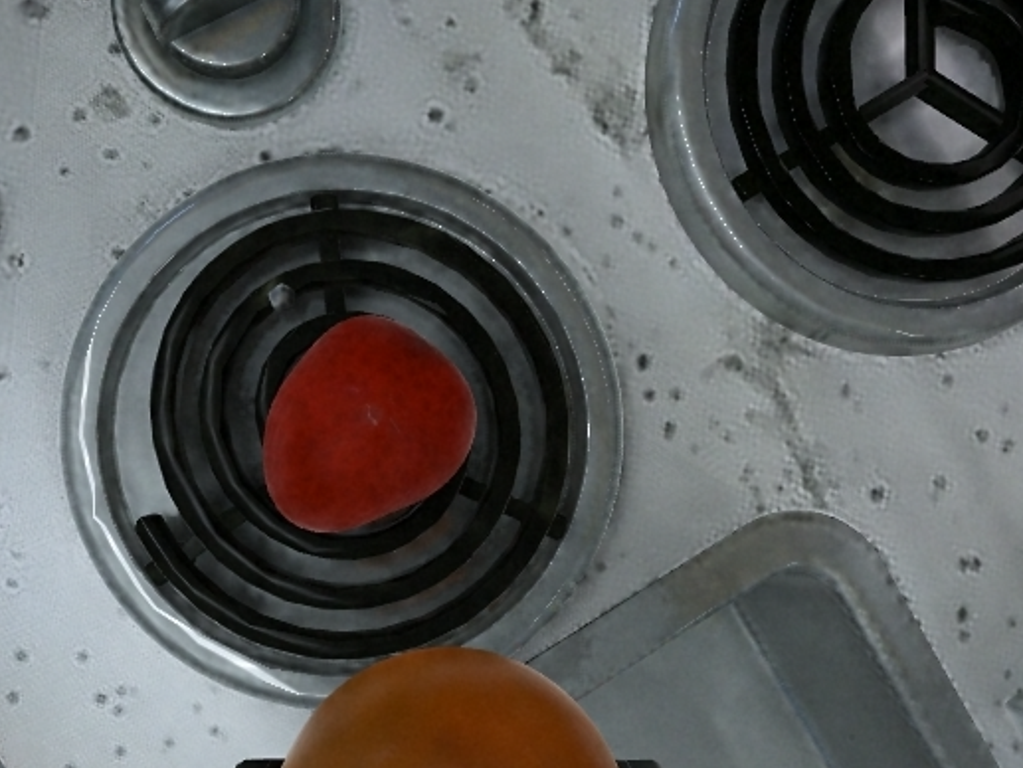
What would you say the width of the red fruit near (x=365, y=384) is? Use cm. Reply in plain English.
In reality, the red fruit near (x=365, y=384) is 4.5 cm wide.

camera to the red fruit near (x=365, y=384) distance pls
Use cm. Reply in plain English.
The red fruit near (x=365, y=384) has a depth from the camera of 16.6 cm.

